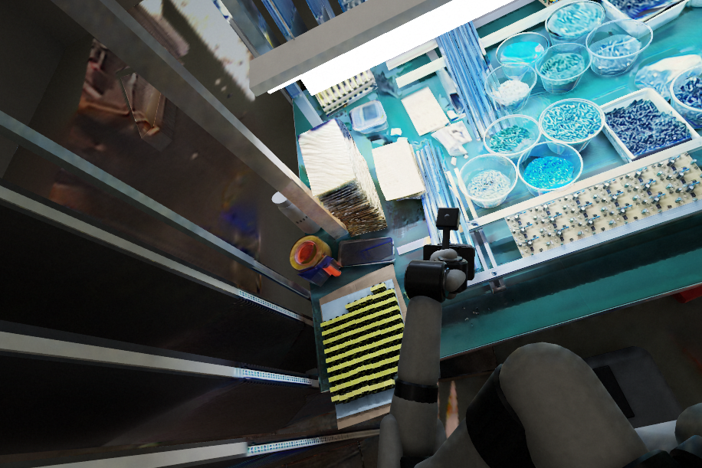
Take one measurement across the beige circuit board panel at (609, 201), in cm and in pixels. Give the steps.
True size ~ 10.9 cm
Opposite edges: (603, 181), (618, 225)
Size in the image = sqrt((618 - 603)**2 + (225 - 181)**2) = 46 px
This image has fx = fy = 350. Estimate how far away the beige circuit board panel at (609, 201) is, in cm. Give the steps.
Depth = focal length * true size / size in the image = 350 * 10.9 / 46 = 82.9 cm
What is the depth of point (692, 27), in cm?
97.4
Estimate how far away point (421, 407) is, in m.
0.473
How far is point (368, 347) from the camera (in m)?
0.869
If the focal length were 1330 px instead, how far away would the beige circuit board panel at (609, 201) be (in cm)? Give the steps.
Depth = focal length * true size / size in the image = 1330 * 10.9 / 46 = 315.2 cm
